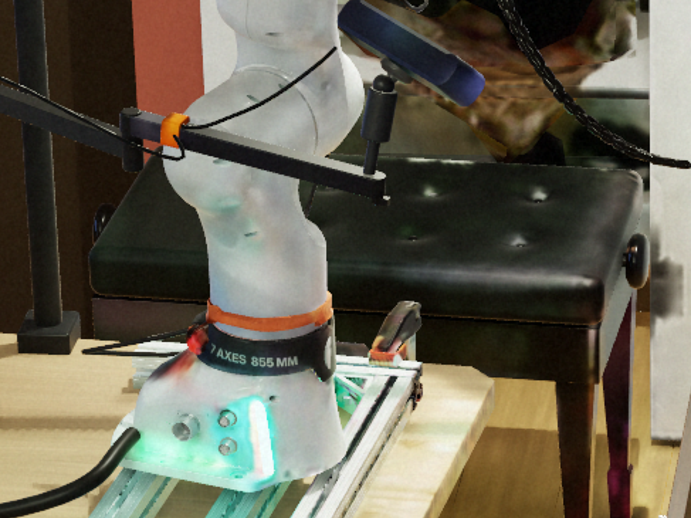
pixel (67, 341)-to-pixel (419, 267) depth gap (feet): 3
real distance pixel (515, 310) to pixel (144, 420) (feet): 4
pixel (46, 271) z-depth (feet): 16
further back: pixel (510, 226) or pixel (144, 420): pixel (510, 226)
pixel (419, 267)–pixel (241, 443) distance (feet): 4
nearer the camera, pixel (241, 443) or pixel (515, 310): pixel (241, 443)
